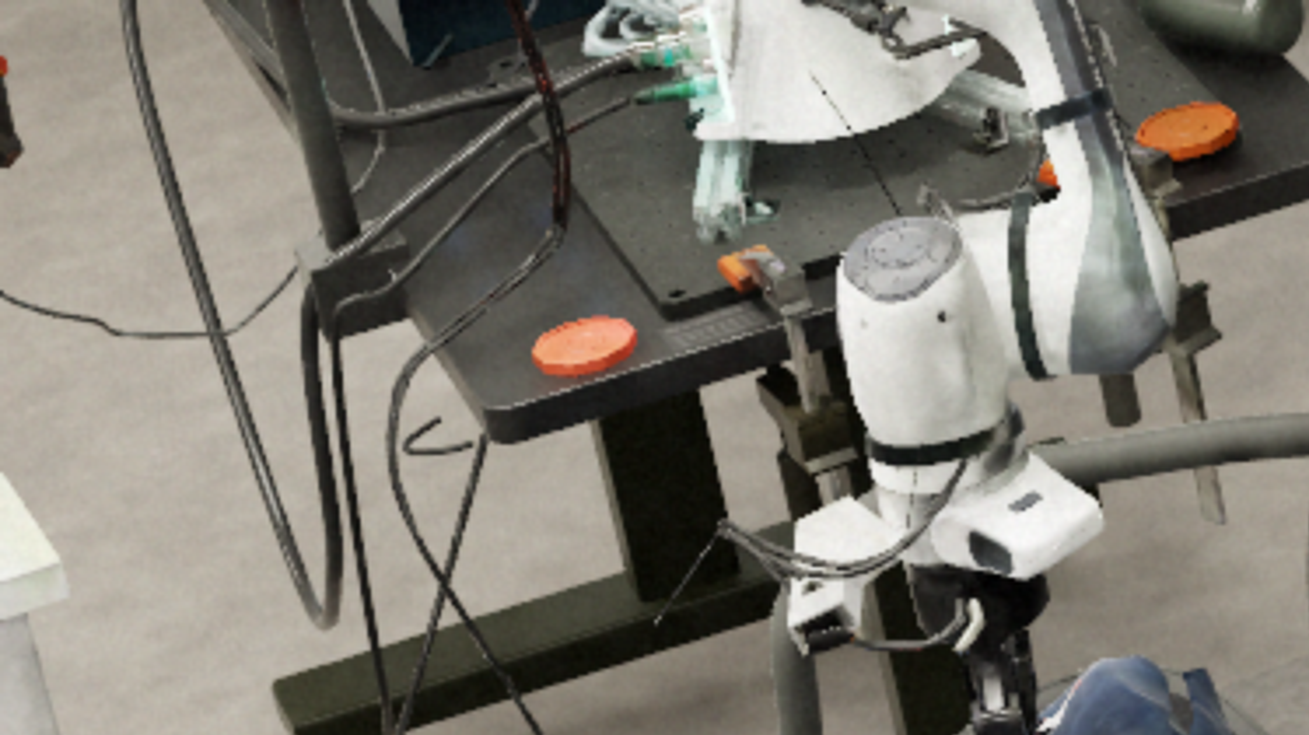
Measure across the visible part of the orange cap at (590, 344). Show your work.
True size ≈ 6.5 cm
Endpoints: (532, 359), (636, 333)
Size in pixels = sqrt((636 - 532)^2 + (359 - 333)^2) = 107 px
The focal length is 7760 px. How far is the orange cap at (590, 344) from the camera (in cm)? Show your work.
Distance = focal length * true size / size in pixels = 7760 * 6.5 / 107 = 471.4 cm
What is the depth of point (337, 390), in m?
4.848
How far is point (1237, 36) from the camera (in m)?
4.886
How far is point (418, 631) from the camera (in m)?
6.113
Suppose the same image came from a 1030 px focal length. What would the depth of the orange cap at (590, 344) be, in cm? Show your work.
Distance = focal length * true size / size in pixels = 1030 * 6.5 / 107 = 62.6 cm
